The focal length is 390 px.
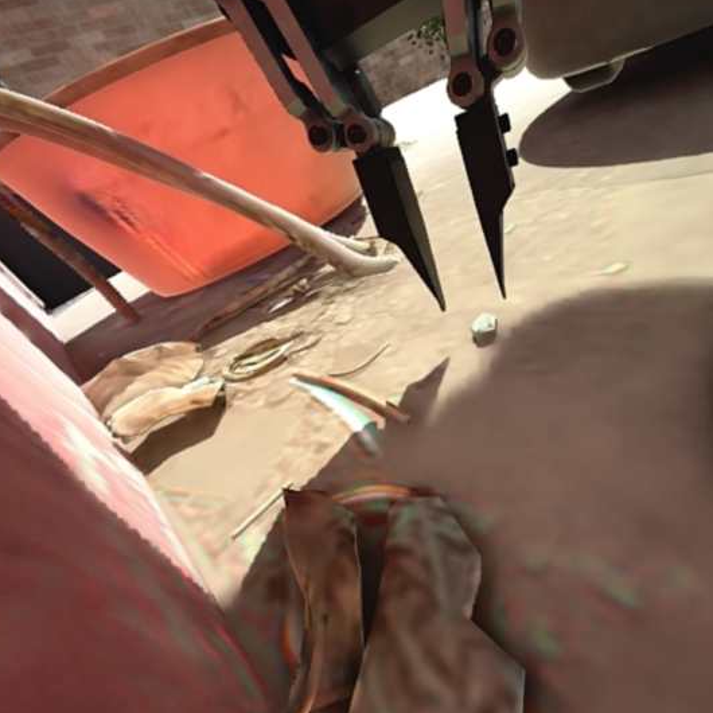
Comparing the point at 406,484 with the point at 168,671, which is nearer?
the point at 168,671

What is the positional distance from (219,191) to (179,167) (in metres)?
0.035

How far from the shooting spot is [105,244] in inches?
17.80

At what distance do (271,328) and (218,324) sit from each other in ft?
0.250

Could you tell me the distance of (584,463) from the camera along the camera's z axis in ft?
0.286

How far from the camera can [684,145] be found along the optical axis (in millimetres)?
208

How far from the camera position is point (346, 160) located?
47.5 centimetres

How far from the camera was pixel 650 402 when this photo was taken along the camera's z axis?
0.091 meters

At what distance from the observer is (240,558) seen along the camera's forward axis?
0.380 feet

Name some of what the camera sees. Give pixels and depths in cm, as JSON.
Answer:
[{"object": "tan leaf", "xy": [128, 423], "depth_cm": 18.8}]

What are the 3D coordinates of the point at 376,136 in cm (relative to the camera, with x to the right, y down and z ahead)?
(0.8, -6.9, 12.1)

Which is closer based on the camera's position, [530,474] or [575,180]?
[530,474]

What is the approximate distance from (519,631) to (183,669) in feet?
0.187

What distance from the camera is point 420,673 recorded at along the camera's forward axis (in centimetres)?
6.5

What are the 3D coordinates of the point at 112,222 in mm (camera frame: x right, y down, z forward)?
(-238, -134, 416)

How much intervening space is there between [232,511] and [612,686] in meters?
0.111

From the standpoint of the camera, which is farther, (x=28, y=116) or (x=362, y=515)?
(x=28, y=116)

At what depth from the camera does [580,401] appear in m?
0.101
